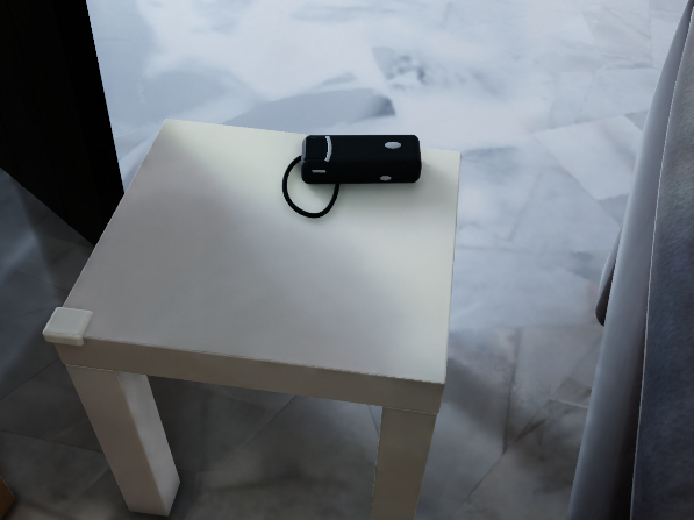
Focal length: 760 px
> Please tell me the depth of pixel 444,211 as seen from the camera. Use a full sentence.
From the lens, pixel 444,211 is about 30.5 inches away.
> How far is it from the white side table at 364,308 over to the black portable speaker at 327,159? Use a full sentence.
The white side table at 364,308 and the black portable speaker at 327,159 are 7.0 inches apart.
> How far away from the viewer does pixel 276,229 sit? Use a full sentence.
The distance between the lens and pixel 276,229 is 29.4 inches.
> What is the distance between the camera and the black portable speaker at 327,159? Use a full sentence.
The camera is separated from the black portable speaker at 327,159 by 30.6 inches.
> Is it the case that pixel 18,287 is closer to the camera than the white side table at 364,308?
Nope.
